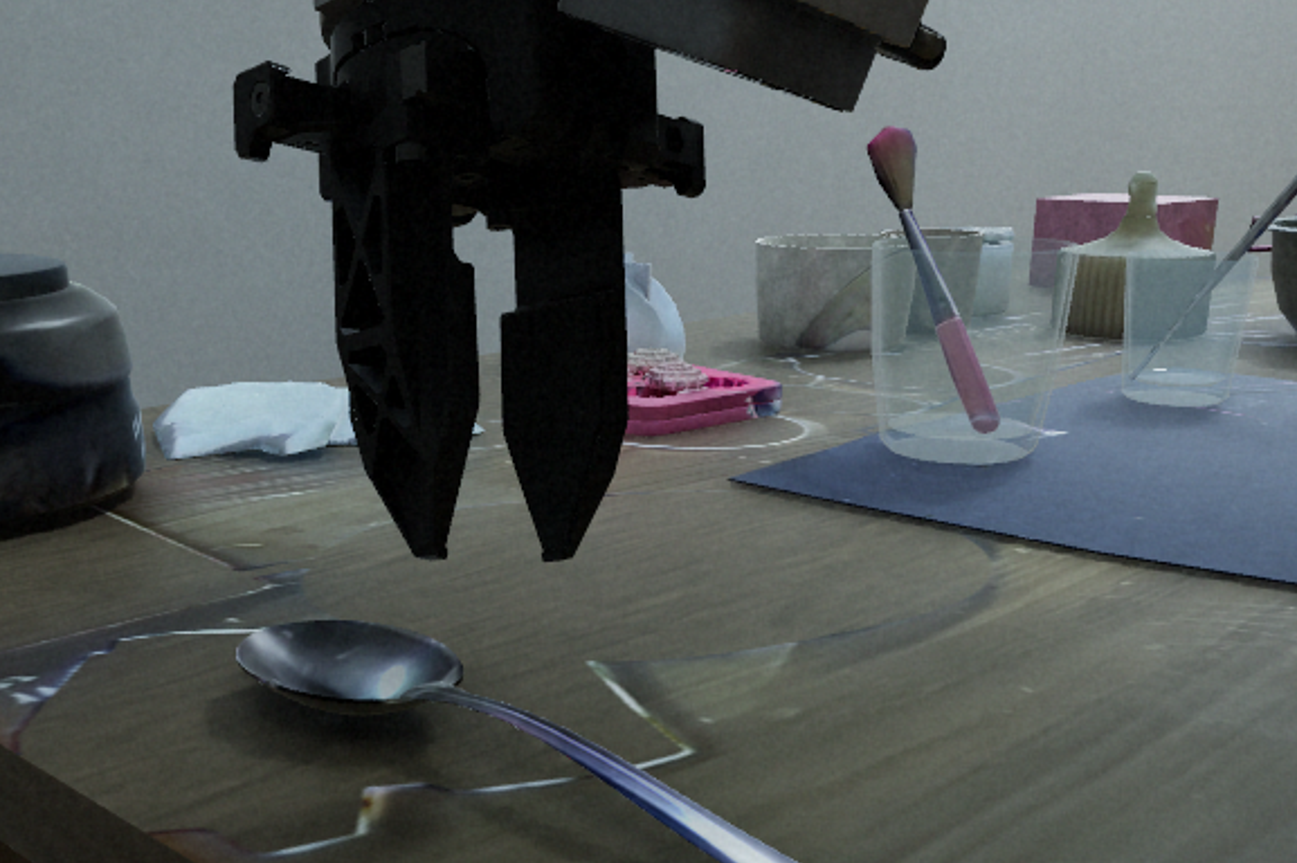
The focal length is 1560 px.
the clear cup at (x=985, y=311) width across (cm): 6.6
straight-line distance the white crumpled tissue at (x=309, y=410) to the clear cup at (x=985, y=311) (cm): 26.4
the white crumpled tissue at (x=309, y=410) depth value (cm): 63.7
